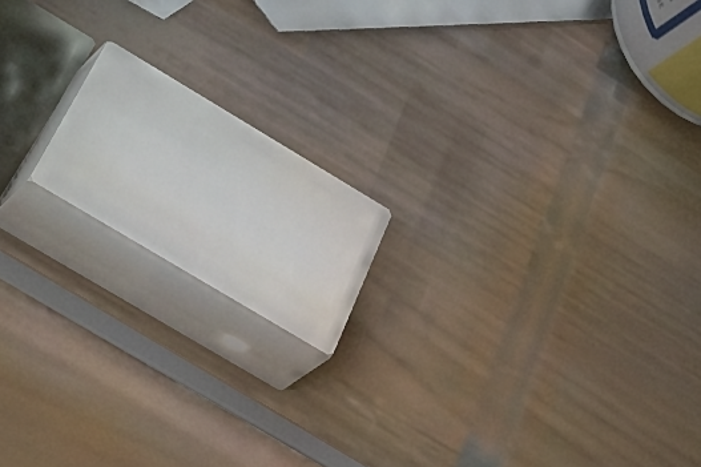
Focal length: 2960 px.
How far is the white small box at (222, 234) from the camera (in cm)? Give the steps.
True size ≈ 14.4 cm
Edge pixels: (43, 127), (351, 311)
Size in the image = sqrt((351 - 43)^2 + (311 - 127)^2) = 359 px
Distance from the camera = focal length * true size / size in the image = 2960 * 14.4 / 359 = 118.7 cm
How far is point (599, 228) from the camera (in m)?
1.313
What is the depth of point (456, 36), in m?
1.314
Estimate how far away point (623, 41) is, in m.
1.343
